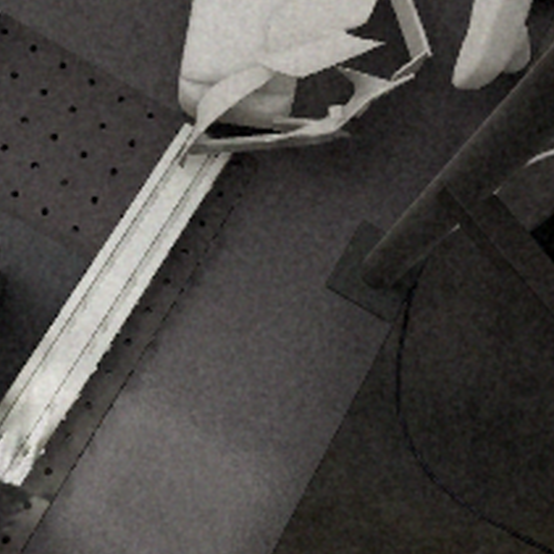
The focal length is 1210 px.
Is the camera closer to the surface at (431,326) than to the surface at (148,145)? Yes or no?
no
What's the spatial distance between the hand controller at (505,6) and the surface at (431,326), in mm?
Going straight from the hand controller at (505,6) to the surface at (431,326) covers 974 millimeters.
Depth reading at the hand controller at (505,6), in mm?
In this image, the depth of the hand controller at (505,6) is roughly 822 millimeters.
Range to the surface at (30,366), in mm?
Looking through the camera, the surface at (30,366) is about 841 millimeters away.
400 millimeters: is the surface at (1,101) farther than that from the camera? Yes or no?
yes
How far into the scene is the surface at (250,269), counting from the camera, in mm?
Relative to the camera, the surface at (250,269) sits at a depth of 900 millimeters.
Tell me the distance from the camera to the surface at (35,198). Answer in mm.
The distance from the camera to the surface at (35,198) is 884 millimeters.
